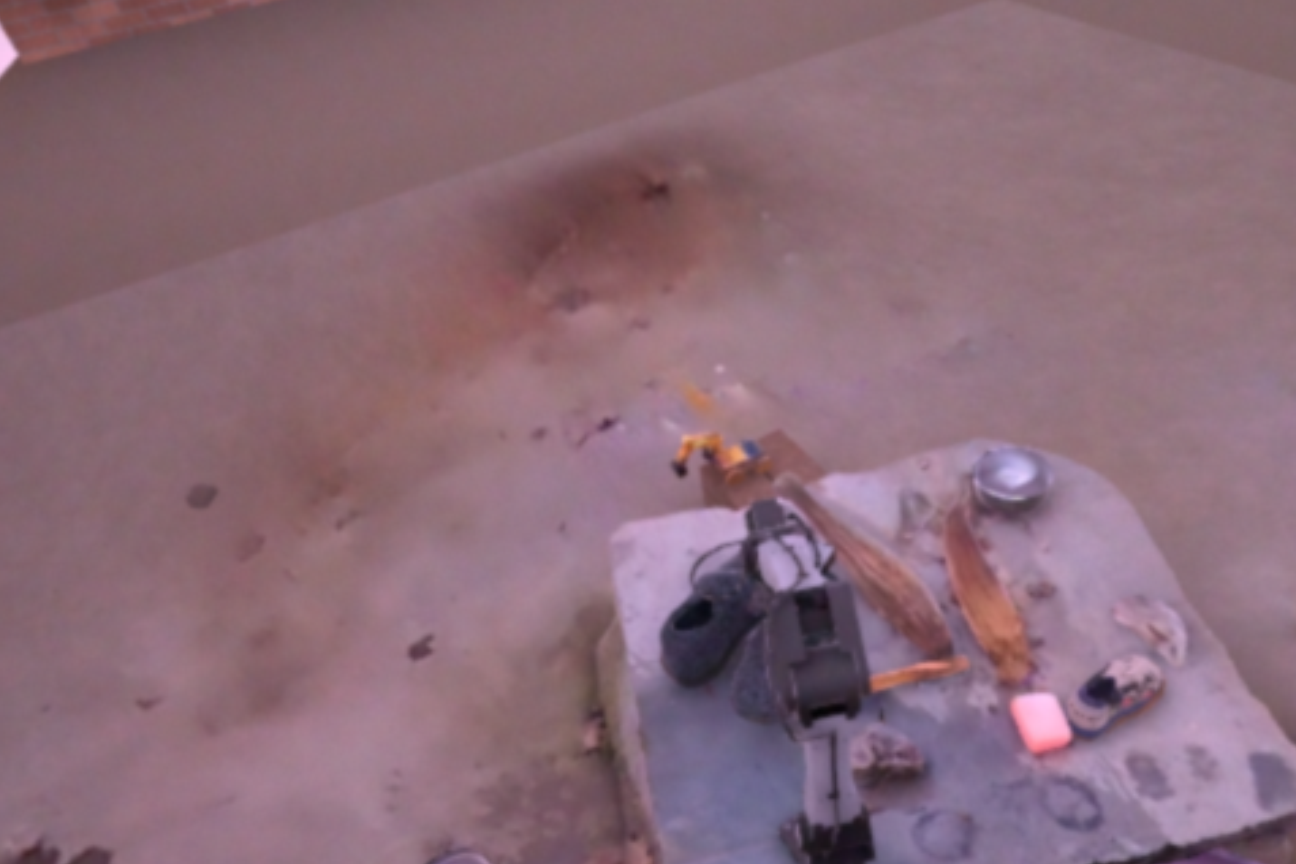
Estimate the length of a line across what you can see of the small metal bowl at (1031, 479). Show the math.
Physical size ≈ 14.2 cm
Edge pixels: (973, 479), (1054, 479)
Size in the image = 1054 − 973 = 81 px
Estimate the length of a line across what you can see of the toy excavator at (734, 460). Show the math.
Physical size ≈ 20.6 cm
Edge pixels: (679, 452), (771, 466)
Size in the image = √((771 − 679)² + (466 − 452)²) = 93 px
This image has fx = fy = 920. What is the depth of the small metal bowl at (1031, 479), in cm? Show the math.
Distance from the camera = focal length × physical size / size in the image = 920 × 14.2 / 81 = 161.3 cm
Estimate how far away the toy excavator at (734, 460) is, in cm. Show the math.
Distance from the camera = focal length × physical size / size in the image = 920 × 20.6 / 93 = 203.8 cm
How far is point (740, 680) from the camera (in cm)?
134.2
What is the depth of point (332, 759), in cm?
180.9
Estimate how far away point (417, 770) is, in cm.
177.2
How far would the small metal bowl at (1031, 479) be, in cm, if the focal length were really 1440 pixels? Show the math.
Distance from the camera = focal length × physical size / size in the image = 1440 × 14.2 / 81 = 252.4 cm
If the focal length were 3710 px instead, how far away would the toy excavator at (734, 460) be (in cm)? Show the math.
Distance from the camera = focal length × physical size / size in the image = 3710 × 20.6 / 93 = 821.8 cm
